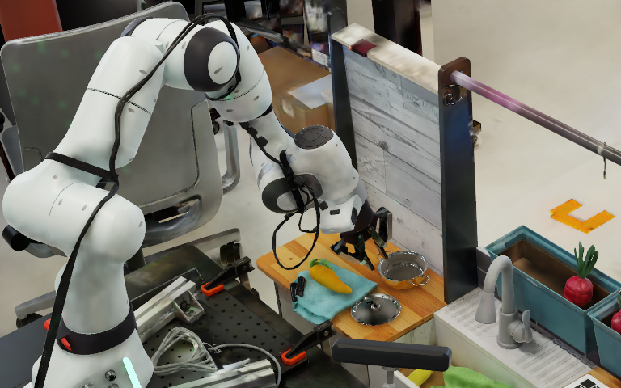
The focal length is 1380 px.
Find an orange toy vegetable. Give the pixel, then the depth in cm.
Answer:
(324,272), 277.1 cm

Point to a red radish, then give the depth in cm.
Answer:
(580, 293), 244.3 cm

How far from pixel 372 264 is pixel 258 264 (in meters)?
0.288

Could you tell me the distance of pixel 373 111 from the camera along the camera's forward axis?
273.5 centimetres

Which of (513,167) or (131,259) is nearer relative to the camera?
(131,259)

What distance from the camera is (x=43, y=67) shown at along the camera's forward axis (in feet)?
9.608

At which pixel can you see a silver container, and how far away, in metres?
(400, 263), 2.820 metres

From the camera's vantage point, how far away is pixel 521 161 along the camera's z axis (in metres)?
4.130

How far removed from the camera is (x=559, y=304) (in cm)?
245.0

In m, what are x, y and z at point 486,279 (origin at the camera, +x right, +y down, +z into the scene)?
(0.309, 0.150, 2.429)

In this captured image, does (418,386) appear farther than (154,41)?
Yes

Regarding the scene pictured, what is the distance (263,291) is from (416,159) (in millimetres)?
1169

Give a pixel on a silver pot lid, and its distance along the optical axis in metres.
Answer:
[388,311], 2.699 metres

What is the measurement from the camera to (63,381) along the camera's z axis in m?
2.241

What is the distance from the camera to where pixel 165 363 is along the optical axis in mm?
2428

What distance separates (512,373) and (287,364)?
0.434 meters

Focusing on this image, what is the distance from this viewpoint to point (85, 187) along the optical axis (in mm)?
2138

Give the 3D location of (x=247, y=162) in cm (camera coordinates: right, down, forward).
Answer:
(-19.6, -10.0, 430.9)

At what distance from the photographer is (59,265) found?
3966 mm

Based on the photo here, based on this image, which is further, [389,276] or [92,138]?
[389,276]

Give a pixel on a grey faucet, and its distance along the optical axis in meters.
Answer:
(484, 317), 2.434 meters

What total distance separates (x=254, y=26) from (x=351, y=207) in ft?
6.075
